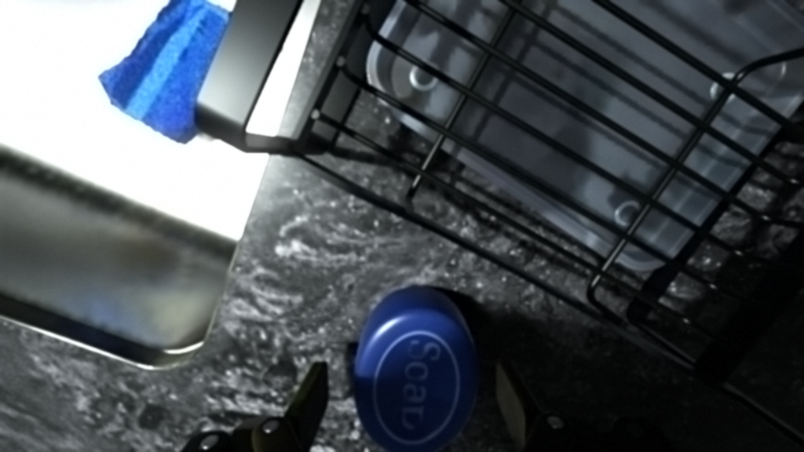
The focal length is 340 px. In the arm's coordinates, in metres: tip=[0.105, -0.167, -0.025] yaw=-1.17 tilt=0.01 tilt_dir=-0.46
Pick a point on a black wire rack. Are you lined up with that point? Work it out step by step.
Black wire rack: pixel (601, 136)
Spot straight below the gripper: (411, 359)
Gap right in the picture ≈ 0.083 m
Gap up in the picture ≈ 0.108 m
Picture right, in the arm's axes = (cos(yaw), sin(yaw)) = (cos(-1.17), sin(-1.17)) = (0.390, -0.921)
Picture up, in the arm's axes = (-sin(yaw), cos(yaw)) = (0.921, 0.390)
Move = gap right * picture right + gap up * picture up = 0.083 * (0.390, -0.921) + 0.108 * (0.921, 0.390) = (0.132, -0.034) m
Target = tip + move = (0.105, -0.167) + (0.132, -0.034) = (0.237, -0.201) m
Distance to move = sqrt(0.132^2 + (-0.034)^2) = 0.136 m
Lined up (within 0.02 m)? 0.136 >= 0.02, so no
